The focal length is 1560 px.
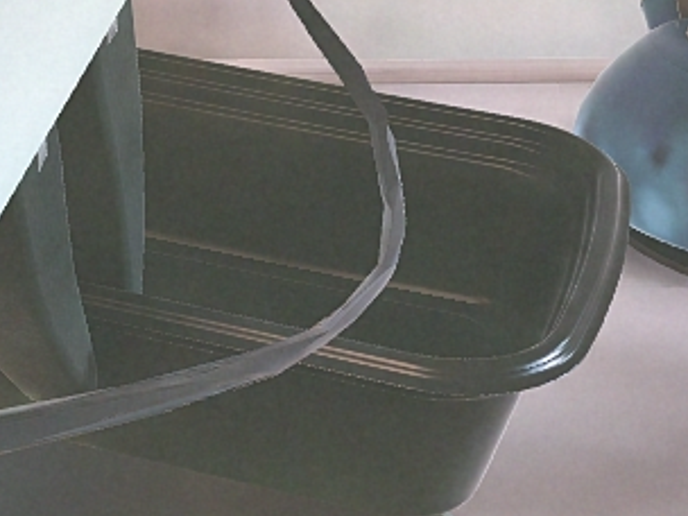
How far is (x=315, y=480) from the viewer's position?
0.350 meters

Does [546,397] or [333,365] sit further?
[546,397]

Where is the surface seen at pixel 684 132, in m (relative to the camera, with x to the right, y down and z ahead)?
(0.183, -0.068, 0.837)

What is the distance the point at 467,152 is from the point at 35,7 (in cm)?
21.1

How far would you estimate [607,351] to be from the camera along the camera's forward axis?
0.771 meters

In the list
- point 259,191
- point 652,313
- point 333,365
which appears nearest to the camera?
point 333,365

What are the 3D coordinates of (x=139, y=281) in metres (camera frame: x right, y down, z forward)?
(-0.044, 0.005, 0.339)

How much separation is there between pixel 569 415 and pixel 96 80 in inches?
18.00

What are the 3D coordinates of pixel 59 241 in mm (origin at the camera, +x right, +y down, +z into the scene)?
(-53, -3, 291)

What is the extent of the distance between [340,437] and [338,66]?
80 millimetres

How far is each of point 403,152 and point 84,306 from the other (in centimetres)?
13.7

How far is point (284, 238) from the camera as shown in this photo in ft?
1.482

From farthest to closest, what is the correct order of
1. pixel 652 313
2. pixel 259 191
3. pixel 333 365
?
1. pixel 652 313
2. pixel 259 191
3. pixel 333 365

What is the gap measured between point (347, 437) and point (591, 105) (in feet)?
1.953

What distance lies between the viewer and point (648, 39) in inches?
35.45

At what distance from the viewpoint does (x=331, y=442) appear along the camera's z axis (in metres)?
0.341

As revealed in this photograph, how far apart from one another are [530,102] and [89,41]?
2.731 ft

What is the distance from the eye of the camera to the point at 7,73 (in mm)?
235

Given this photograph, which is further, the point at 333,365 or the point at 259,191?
the point at 259,191

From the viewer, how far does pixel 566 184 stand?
0.422m

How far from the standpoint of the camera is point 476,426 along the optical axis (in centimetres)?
33.5

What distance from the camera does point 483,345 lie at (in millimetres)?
422
